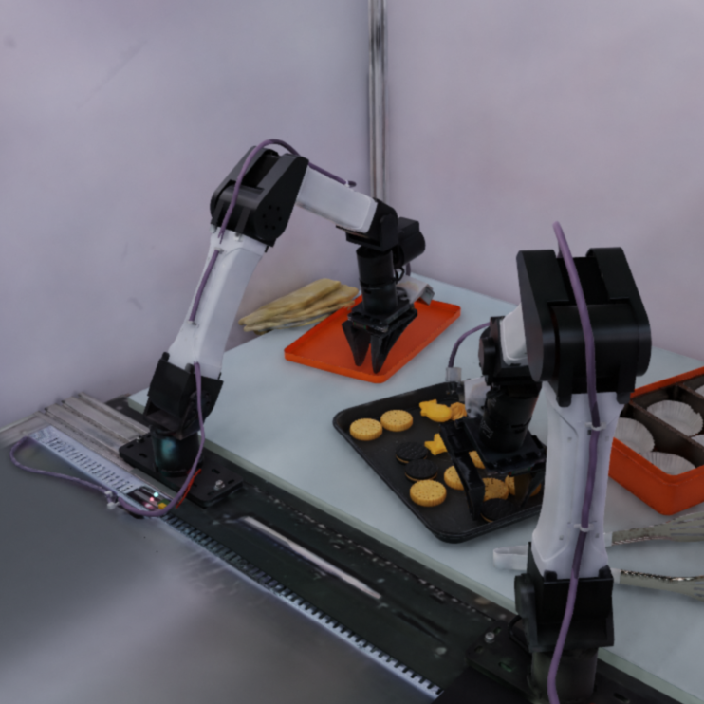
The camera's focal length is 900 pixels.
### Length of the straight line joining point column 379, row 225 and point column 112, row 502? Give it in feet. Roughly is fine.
2

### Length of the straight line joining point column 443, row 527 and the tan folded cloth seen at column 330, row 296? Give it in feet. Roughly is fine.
2

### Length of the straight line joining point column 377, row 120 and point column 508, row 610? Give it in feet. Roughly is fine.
4

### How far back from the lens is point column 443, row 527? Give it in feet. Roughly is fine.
4

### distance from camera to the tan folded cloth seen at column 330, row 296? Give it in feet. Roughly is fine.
6

